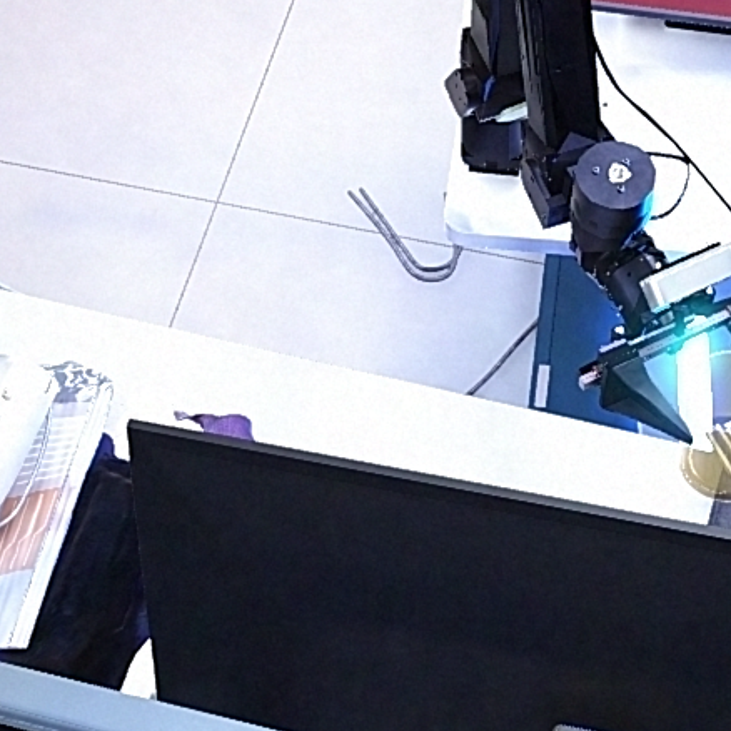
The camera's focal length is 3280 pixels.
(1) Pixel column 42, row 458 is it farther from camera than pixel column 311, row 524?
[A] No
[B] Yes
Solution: [B] Yes
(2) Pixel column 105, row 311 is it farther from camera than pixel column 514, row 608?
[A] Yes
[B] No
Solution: [A] Yes
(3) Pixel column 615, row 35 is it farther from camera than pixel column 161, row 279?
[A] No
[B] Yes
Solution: [A] No
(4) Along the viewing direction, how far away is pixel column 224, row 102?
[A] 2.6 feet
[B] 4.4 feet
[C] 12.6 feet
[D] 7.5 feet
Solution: [C] 12.6 feet
